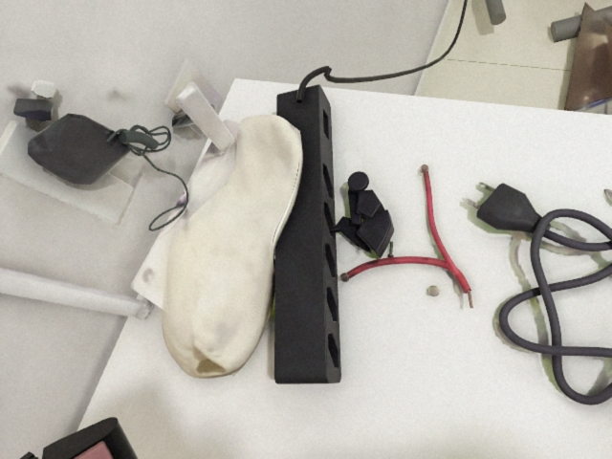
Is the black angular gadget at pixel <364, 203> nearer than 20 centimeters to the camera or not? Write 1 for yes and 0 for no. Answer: 0
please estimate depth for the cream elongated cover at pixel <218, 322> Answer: The cream elongated cover at pixel <218, 322> is at a depth of 37.0 centimeters.
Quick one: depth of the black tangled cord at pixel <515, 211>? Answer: The distance from the camera to the black tangled cord at pixel <515, 211> comes out to 33.0 centimeters.
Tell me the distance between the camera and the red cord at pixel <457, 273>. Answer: The estimated depth of the red cord at pixel <457, 273> from the camera is 34.2 centimeters.
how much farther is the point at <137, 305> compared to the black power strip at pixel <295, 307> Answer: Along the optical axis, the point at <137, 305> is offset behind the black power strip at pixel <295, 307> by 7.6 centimeters.
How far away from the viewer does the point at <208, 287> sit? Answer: In this image, the depth of the point at <208, 287> is roughly 37.5 centimeters.
